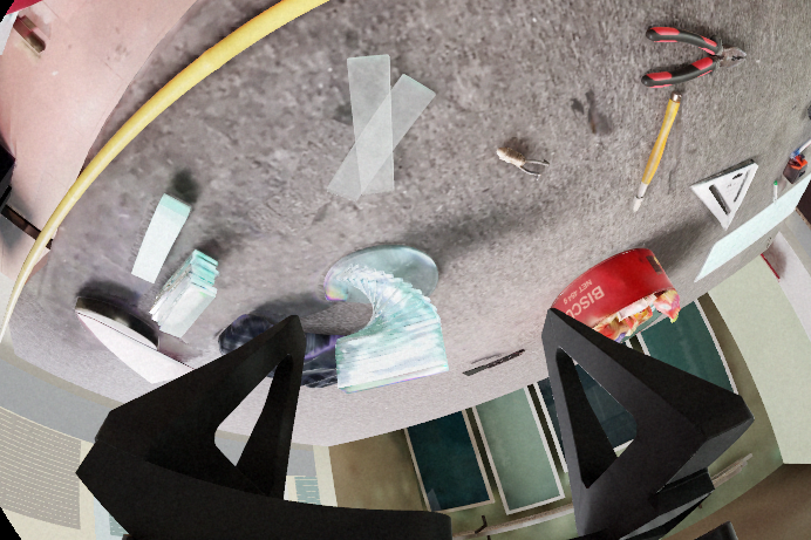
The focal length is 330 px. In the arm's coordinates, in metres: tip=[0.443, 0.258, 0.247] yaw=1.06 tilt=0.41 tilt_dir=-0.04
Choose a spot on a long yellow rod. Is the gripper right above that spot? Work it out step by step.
Long yellow rod: pixel (217, 54)
Going straight down, the gripper lands at: (372, 112)
Gap right in the image ≈ -0.092 m
Gap up in the image ≈ 0.069 m
Image right, in the arm's axes = (cos(yaw), sin(yaw)) = (cos(1.06), sin(1.06)) = (0.489, 0.872)
Image up, in the arm's axes = (-sin(yaw), cos(yaw)) = (-0.872, 0.489)
Move = gap right · image right + gap up · image up = -0.092 · (0.489, 0.872) + 0.069 · (-0.872, 0.489) = (-0.105, -0.046) m
New position = tip + move = (0.443, 0.258) + (-0.105, -0.046) = (0.338, 0.212) m
Length of the move = √((-0.105)² + (-0.046)²) = 0.115 m
Lined up (within 0.02 m)? 0.115 ≥ 0.02, so no
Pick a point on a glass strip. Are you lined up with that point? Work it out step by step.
Glass strip: pixel (367, 135)
Going straight down, the gripper lands at: (372, 112)
Gap right in the image ≈ -0.005 m
Gap up in the image ≈ -0.019 m
Image right, in the arm's axes = (cos(yaw), sin(yaw)) = (cos(1.06), sin(1.06)) = (0.489, 0.872)
Image up, in the arm's axes = (-sin(yaw), cos(yaw)) = (-0.872, 0.489)
Move = gap right · image right + gap up · image up = -0.005 · (0.489, 0.872) + (-0.019) · (-0.872, 0.489) = (0.014, -0.014) m
New position = tip + move = (0.443, 0.258) + (0.014, -0.014) = (0.457, 0.244) m
Length of the move = √(0.014² + (-0.014)²) = 0.01980 m
Lined up (within 0.02 m)? 0.01980 < 0.02, so yes
